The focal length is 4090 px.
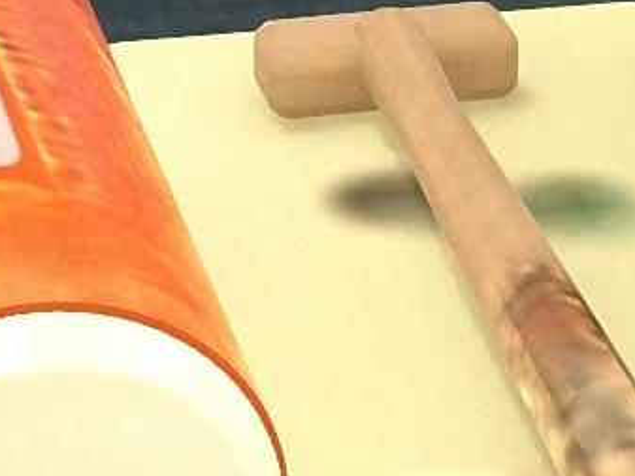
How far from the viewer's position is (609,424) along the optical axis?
490 millimetres

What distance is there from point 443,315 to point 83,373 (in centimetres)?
12.3

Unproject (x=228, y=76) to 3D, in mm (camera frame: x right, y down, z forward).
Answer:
(-13, -24, 615)

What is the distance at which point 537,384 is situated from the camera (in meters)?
0.505

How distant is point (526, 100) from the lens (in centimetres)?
60.8

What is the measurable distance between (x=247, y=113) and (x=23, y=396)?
0.572ft

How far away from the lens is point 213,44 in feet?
2.052

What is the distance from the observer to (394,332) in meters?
0.542

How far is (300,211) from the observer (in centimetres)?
57.4

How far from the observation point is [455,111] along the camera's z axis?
57.2cm

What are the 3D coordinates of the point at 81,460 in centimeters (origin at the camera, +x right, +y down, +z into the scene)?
(-2.5, 2.4, 44.1)

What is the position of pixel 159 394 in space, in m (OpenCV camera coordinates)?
(-0.017, 0.017, 0.434)

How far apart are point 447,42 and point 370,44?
1.2 cm

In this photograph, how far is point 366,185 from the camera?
582 mm

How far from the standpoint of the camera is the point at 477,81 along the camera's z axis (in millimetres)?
601
